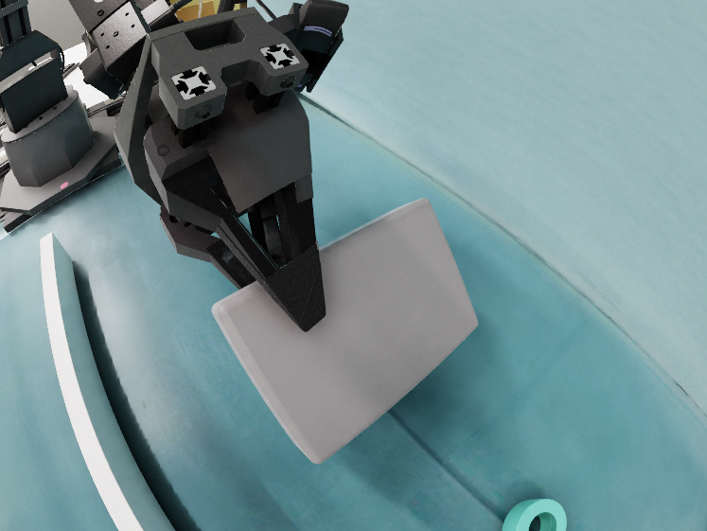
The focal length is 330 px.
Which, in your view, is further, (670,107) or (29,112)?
(29,112)

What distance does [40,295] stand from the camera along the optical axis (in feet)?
0.708

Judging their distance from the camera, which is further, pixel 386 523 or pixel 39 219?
pixel 39 219

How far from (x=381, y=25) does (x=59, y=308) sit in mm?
425

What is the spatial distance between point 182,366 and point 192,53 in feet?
0.665

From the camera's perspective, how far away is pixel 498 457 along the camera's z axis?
19.0 cm

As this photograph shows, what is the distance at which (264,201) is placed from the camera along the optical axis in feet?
0.448

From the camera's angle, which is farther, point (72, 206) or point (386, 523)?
point (72, 206)

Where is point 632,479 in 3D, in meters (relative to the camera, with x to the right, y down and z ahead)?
(0.243, 0.187, 0.170)

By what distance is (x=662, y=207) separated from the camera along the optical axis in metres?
0.199

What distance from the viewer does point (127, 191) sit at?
0.307 m

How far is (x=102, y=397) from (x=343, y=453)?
0.566ft

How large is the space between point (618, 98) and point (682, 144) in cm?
6.9

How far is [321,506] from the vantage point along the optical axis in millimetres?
164

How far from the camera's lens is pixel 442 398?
21.6 cm

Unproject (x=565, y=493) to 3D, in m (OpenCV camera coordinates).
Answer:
(0.159, 0.172, 0.170)

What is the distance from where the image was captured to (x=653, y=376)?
0.232 metres
